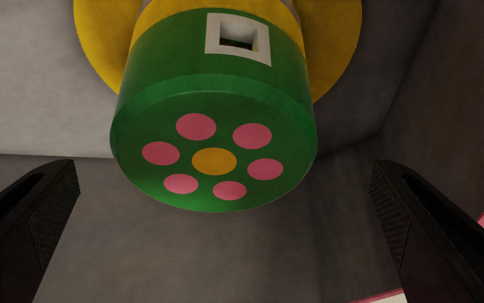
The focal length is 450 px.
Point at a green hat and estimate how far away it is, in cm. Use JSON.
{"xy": [178, 122], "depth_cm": 10.0}
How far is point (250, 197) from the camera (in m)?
0.123
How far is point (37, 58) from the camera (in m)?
0.151
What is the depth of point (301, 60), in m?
0.115
